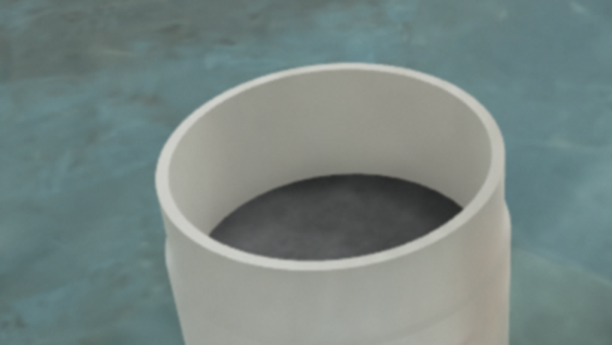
more distant: the spot at pixel (393, 260) or the spot at pixel (179, 172): the spot at pixel (179, 172)
the spot at pixel (347, 329) depth: 167 millimeters
3D distance between the spot at pixel (493, 277) and the spot at pixel (179, 172): 52 millimeters
greater camera distance (the spot at pixel (239, 206), the spot at pixel (314, 321)): the spot at pixel (239, 206)
camera depth of the spot at pixel (493, 277): 177 millimeters
direct distance the spot at pixel (239, 206)–the spot at pixel (314, 321): 47 millimeters
the spot at pixel (347, 329) to the spot at pixel (393, 260) straight line: 13 millimeters
distance from camera to the spot at pixel (291, 338): 169 millimeters
